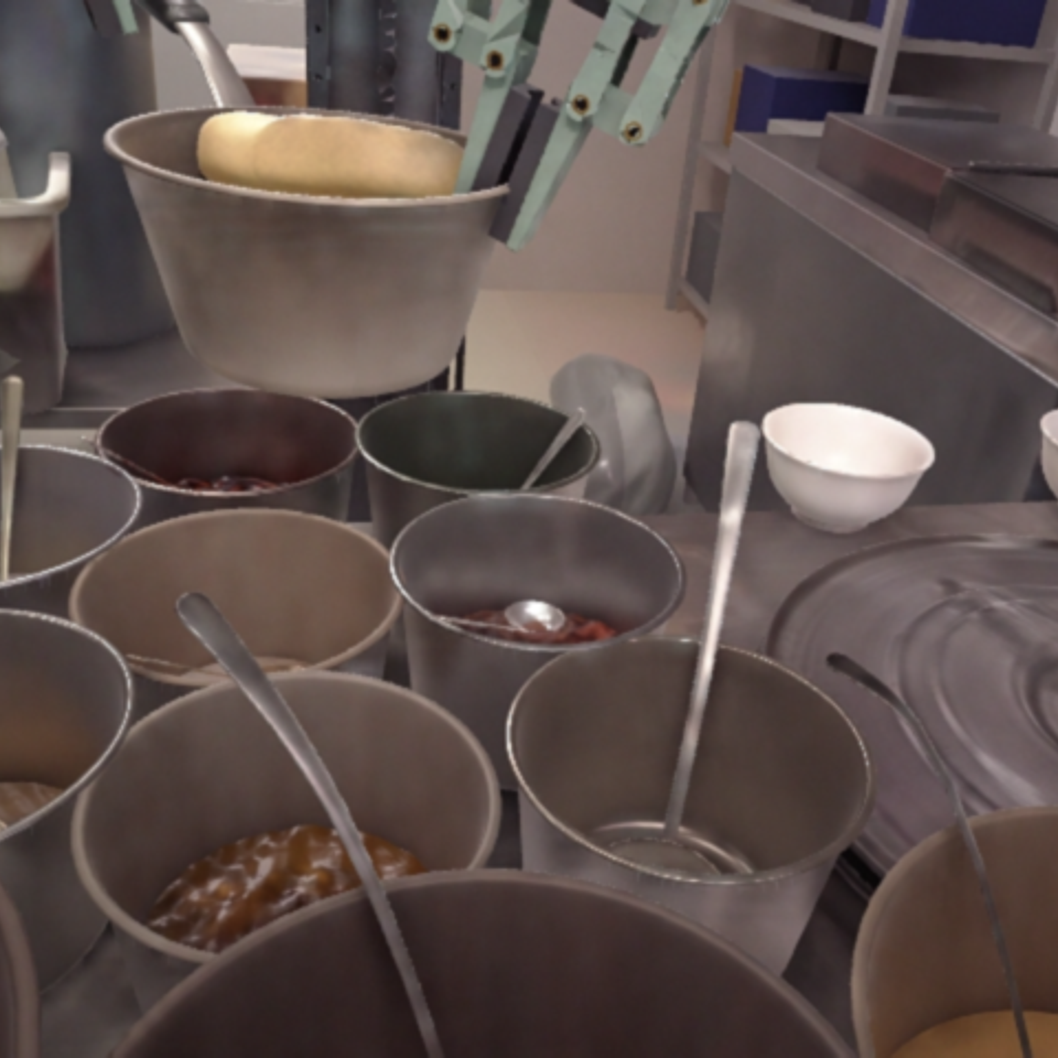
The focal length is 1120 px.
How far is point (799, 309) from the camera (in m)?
1.88
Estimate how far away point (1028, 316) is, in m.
1.29
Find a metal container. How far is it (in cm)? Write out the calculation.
Pixel: (309, 296)
Edges: (103, 136), (469, 317)
Size in pixels = √((469 − 103)² + (317 − 136)²) = 408 px
Real size ≈ 13.9 cm
Depth = focal length × real size / size in pixels = 1120 × 13.9 / 408 = 38.2 cm
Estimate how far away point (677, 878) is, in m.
0.35
